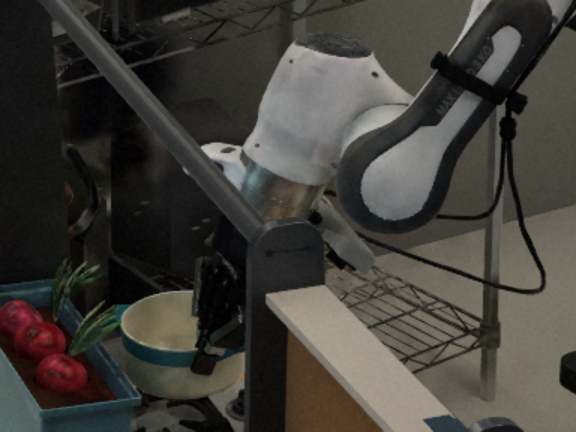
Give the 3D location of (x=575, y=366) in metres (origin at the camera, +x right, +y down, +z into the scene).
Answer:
(0.279, 0.146, 2.615)

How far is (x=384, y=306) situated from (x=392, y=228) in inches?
73.01

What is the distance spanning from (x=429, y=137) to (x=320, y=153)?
0.441 ft

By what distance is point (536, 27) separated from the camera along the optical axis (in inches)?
93.94

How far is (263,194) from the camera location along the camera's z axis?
249.8 centimetres

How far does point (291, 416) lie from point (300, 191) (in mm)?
480

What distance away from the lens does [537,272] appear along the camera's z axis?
4.39 meters

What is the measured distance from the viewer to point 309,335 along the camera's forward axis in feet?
6.39

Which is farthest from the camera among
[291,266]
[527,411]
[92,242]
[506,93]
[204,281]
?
[527,411]

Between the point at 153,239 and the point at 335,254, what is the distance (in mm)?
1550

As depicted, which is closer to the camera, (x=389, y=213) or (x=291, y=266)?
(x=291, y=266)

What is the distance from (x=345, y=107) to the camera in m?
2.48

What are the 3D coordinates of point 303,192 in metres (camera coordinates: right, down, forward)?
(0.015, -0.022, 2.501)

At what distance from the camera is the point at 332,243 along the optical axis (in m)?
2.54

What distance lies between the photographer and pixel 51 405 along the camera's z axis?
2507mm

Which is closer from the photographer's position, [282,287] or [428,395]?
[428,395]

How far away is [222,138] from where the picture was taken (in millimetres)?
4005
